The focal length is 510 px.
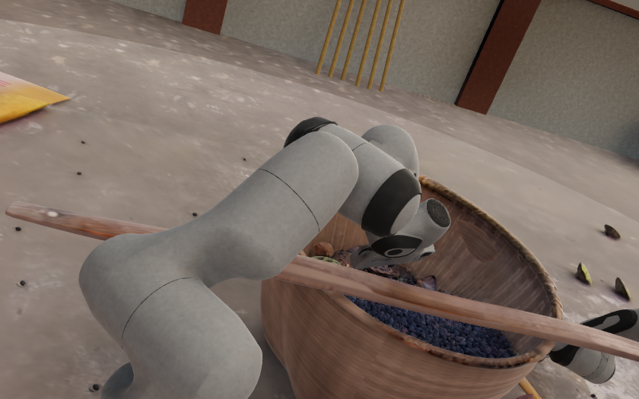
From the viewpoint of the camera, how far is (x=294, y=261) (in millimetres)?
891

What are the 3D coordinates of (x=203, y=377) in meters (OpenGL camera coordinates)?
(-0.109, -0.167, -0.473)

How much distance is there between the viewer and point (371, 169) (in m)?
0.681

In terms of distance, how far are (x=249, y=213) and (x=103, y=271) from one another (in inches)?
6.73

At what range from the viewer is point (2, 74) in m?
2.247

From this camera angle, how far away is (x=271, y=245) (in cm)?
56.2

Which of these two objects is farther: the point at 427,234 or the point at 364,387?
the point at 427,234

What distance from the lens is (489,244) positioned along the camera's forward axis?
142.9 centimetres

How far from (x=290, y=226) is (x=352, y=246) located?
3.212 feet

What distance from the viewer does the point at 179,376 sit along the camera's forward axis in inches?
18.83

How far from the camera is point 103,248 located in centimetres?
57.2

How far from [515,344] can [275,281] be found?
2.058 ft

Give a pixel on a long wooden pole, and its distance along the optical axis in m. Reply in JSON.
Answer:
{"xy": [397, 296], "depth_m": 0.922}

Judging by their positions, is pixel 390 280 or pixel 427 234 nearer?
pixel 390 280

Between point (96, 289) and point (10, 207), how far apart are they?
1.133 feet

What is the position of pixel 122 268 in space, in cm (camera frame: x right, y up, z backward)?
(-21.3, -7.5, -54.5)

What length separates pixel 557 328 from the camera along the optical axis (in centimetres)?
102.0

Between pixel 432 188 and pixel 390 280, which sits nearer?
pixel 390 280
